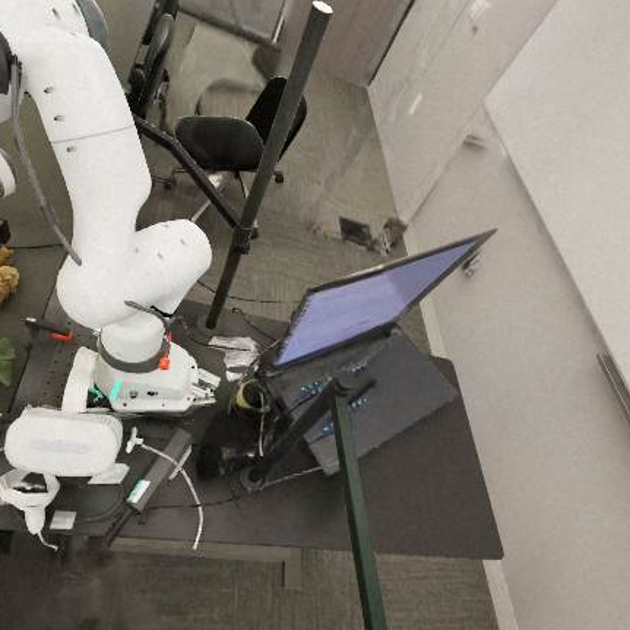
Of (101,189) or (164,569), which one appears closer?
(101,189)

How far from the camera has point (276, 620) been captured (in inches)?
60.40

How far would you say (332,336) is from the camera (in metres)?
1.116

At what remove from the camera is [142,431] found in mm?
873

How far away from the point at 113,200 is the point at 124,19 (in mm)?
2122

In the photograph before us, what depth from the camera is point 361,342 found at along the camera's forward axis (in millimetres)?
1276

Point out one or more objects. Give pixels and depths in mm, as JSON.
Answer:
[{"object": "vr controller", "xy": [35, 486], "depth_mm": 668}, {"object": "vr headset", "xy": [67, 431], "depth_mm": 614}]

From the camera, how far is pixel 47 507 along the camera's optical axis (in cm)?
72.8

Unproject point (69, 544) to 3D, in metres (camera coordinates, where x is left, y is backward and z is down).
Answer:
(0.810, -1.293, 0.760)

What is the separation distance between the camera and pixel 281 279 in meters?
2.616

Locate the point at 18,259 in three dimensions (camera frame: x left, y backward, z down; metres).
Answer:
(0.835, -1.154, -0.151)

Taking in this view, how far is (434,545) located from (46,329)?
1.034m

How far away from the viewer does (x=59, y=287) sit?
564mm

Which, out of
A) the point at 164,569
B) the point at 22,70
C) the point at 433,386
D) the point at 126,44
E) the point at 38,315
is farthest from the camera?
the point at 126,44

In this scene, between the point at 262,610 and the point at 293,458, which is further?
the point at 262,610

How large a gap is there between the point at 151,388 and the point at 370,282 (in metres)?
0.524

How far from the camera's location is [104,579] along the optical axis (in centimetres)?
137.0

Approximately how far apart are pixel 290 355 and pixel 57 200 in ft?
3.049
